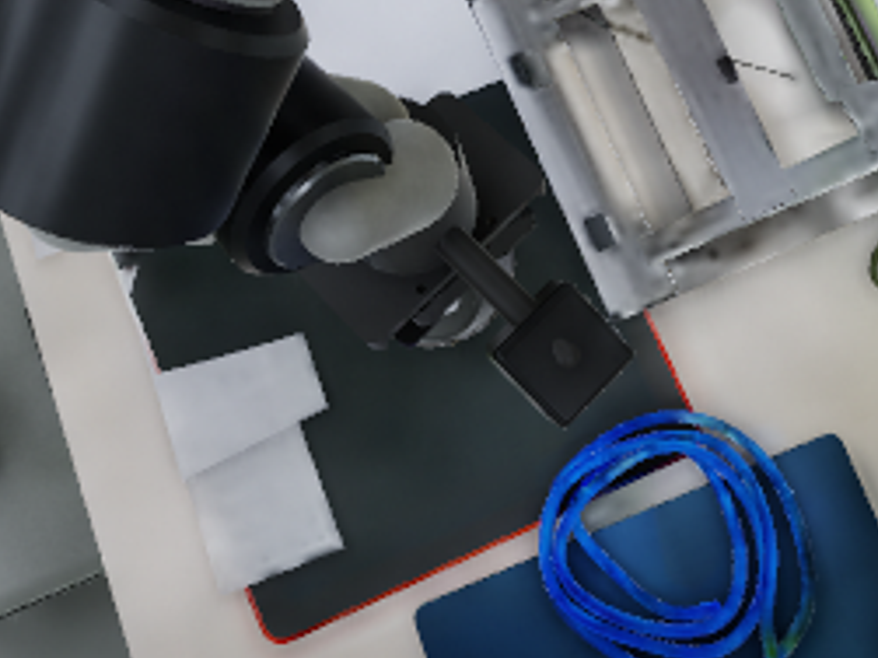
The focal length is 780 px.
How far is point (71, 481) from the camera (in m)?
0.955
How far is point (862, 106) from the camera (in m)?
0.464
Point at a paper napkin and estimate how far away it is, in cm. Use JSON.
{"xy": [271, 519], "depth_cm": 45.7}
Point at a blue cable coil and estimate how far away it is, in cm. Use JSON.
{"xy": [575, 617], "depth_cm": 45.4}
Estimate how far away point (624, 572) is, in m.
0.472
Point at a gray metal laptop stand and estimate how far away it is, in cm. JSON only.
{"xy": [746, 211], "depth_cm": 48.4}
